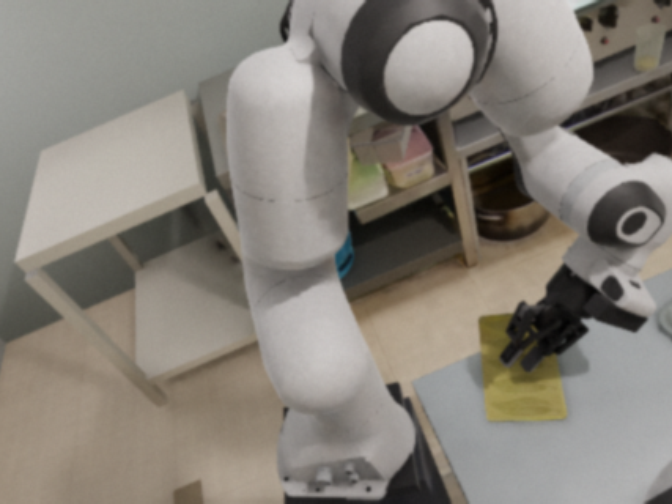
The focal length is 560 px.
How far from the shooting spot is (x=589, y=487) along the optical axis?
75.5 cm

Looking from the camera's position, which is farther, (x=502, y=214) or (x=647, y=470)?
(x=502, y=214)

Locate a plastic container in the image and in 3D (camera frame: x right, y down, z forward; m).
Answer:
(403, 172), at (0.214, -0.252, 1.766)

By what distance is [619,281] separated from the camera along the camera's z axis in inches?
27.64

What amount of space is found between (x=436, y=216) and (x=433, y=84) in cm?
177.2

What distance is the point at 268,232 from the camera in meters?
0.50

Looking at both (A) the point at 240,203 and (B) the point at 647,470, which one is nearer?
(A) the point at 240,203

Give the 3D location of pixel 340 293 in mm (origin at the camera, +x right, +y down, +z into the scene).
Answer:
(5, 47, 620)

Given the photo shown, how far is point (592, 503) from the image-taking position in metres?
0.74

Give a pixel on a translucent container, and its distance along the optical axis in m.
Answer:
[653,37], 1.645 m

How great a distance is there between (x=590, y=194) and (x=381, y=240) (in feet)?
4.86

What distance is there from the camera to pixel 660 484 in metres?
0.26

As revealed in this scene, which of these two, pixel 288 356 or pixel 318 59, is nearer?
pixel 318 59

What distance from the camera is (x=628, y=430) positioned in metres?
0.79

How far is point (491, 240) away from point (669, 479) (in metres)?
1.97

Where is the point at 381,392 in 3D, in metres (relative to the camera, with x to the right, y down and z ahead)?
(0.061, 0.189, 0.748)

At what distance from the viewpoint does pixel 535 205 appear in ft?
6.67

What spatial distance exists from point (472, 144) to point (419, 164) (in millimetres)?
175

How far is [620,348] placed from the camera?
0.88 metres
